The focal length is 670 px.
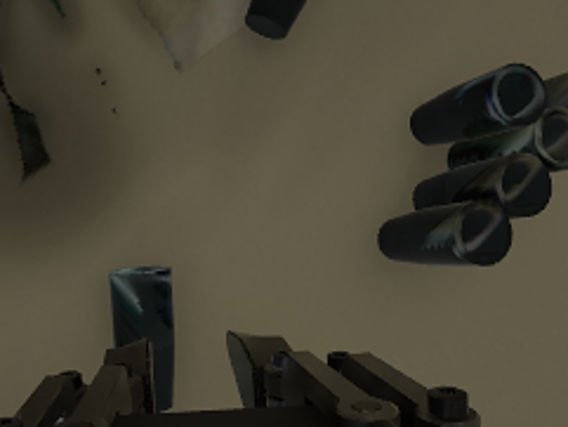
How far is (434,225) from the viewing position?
0.268 metres

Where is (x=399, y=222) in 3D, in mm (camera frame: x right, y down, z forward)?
(43, 4, 292)

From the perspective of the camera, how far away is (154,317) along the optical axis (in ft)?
0.780

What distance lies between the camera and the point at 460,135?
11.56 inches

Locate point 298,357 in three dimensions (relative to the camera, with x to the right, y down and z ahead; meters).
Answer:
(0.002, 0.032, 0.156)

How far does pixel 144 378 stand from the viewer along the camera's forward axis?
0.169m

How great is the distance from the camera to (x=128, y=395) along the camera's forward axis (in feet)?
0.503

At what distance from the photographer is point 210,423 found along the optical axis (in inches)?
5.29

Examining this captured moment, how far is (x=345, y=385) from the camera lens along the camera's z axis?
0.452 ft

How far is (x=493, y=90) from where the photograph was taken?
269mm

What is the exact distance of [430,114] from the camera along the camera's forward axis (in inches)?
11.88
